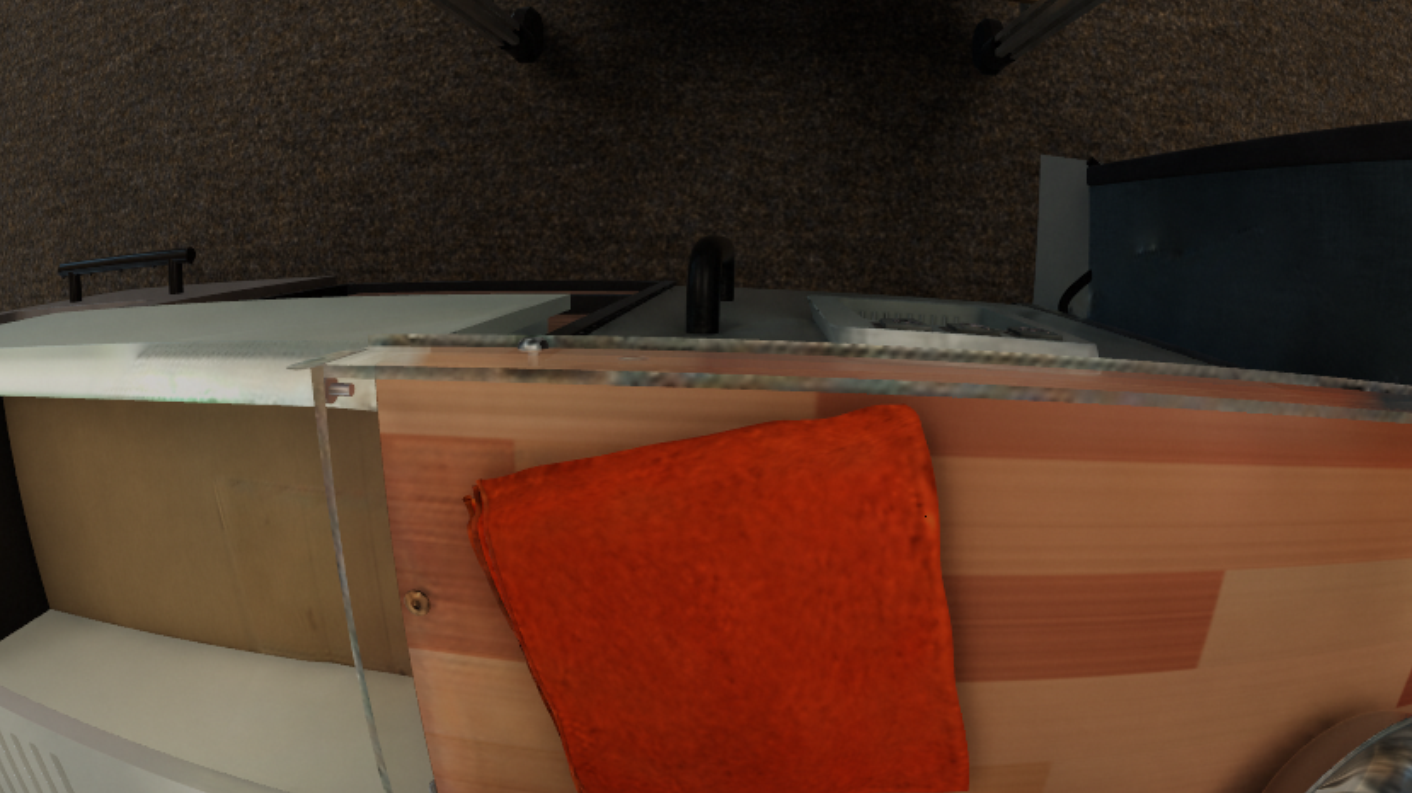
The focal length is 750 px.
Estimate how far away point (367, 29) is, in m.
0.634
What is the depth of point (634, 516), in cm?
16.3
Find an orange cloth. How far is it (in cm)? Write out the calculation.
Position in the image: (700, 616)
Edges: (521, 649), (945, 595)
Apparent size = sqrt((945 - 521)^2 + (649 - 595)^2) = 427 px
Physical size ≈ 10.2 cm
Distance from the camera = focal length * physical size / apparent size = 750 * 10.2 / 427 = 17.9 cm
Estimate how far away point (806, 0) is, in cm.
61.0
